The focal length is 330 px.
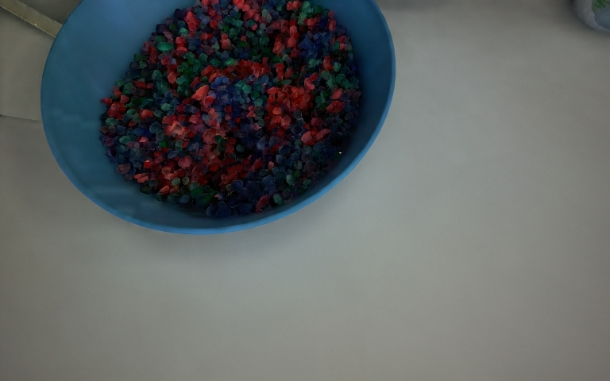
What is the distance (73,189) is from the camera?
220mm

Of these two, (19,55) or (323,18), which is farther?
(19,55)

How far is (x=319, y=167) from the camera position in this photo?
166 mm

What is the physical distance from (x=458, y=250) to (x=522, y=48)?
15.8 cm

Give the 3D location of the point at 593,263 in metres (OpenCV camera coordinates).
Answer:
(0.166, 0.042, 0.192)

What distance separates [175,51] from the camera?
0.669 ft

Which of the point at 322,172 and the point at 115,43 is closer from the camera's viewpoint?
the point at 322,172

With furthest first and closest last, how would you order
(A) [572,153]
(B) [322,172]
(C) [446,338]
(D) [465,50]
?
(D) [465,50] → (A) [572,153] → (C) [446,338] → (B) [322,172]

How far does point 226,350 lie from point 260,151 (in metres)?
0.112

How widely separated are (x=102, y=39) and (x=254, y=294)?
0.171 metres

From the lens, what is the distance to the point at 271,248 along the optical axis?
0.202 meters

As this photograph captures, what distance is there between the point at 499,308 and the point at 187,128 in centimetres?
20.2

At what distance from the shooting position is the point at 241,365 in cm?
18.3

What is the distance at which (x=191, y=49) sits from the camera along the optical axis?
0.672 ft

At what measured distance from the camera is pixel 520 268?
193mm

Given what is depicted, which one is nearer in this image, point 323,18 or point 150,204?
point 150,204

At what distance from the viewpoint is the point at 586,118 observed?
22.1cm

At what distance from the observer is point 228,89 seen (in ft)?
0.594

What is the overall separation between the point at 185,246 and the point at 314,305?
0.282ft

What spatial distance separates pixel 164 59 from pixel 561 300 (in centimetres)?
26.8

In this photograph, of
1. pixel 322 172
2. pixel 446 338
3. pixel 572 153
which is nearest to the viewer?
pixel 322 172

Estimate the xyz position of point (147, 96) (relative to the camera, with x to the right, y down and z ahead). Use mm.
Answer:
(-95, -57, 200)

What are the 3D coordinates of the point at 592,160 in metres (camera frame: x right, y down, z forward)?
(0.183, -0.019, 0.211)
